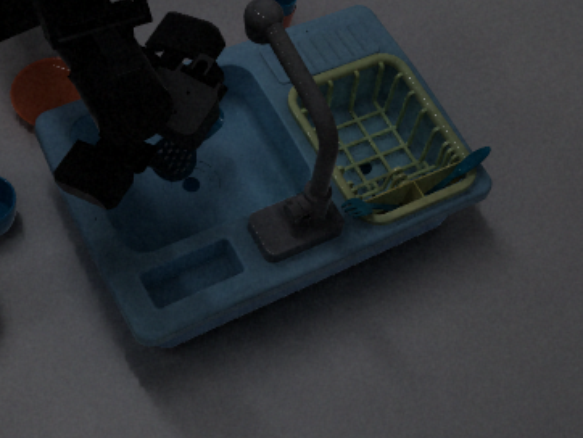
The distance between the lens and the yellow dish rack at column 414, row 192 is 986 millimeters.
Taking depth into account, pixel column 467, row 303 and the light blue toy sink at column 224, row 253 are 266 millimeters apart.
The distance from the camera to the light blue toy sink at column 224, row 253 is 954 millimeters.
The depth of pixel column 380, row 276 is 1042 millimeters.
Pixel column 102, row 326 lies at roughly 980 millimeters from the camera.
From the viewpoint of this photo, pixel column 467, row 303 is 1038 millimeters away.
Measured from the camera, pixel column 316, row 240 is 931 millimeters away.
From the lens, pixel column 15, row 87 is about 1088 millimeters away.
